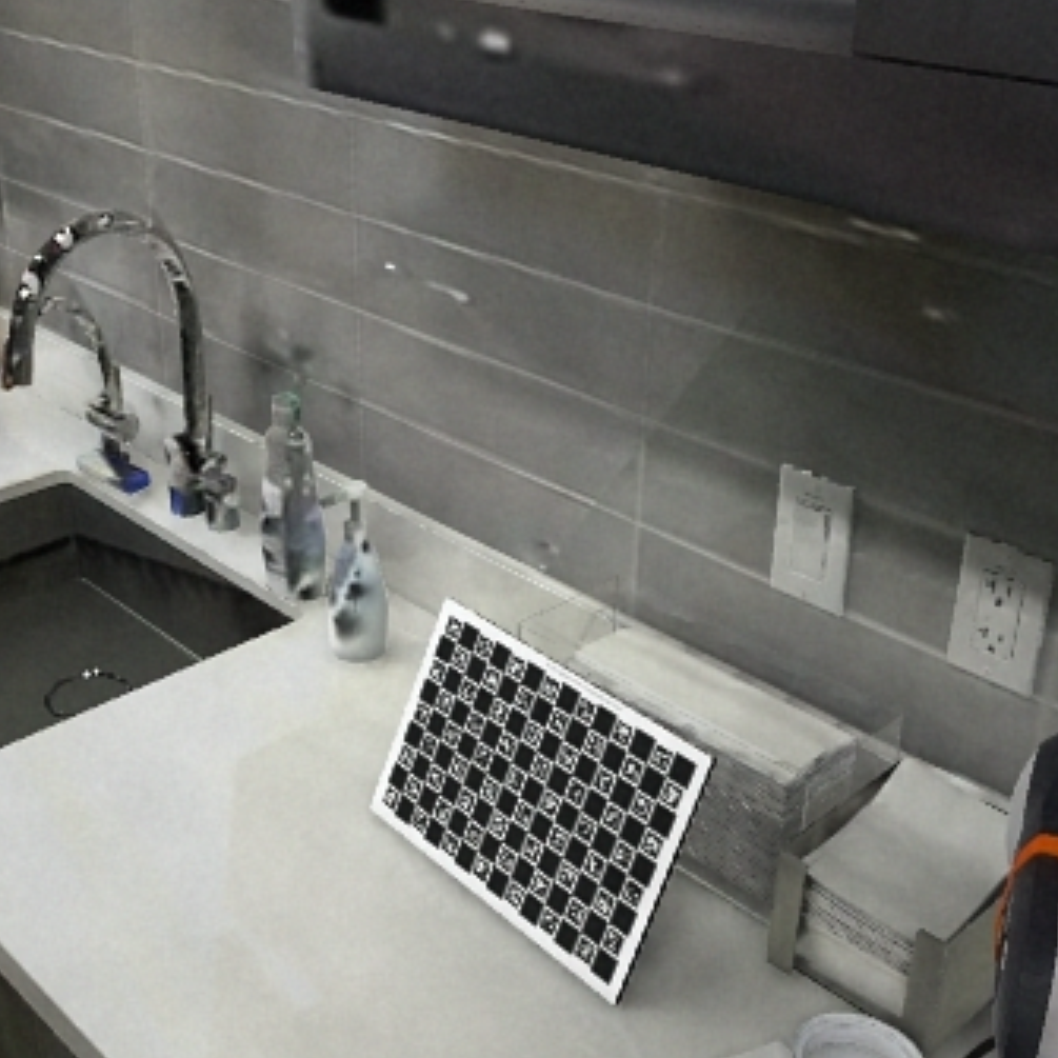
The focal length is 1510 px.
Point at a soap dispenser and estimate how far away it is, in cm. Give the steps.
Pixel: (364, 598)
Opposite edges: (348, 480), (362, 662)
Size in the image = √((362 − 348)² + (662 − 480)²) = 183 px
Actual size ≈ 19.6 cm
Distance from the camera = focal length × actual size / size in the image = 1510 × 19.6 / 183 = 161.7 cm
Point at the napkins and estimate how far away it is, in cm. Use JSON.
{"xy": [835, 949], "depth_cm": 113.0}
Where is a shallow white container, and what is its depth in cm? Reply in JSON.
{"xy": [892, 1056], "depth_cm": 108.0}
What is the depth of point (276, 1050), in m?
1.092
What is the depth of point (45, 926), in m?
1.208
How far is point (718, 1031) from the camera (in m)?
1.107
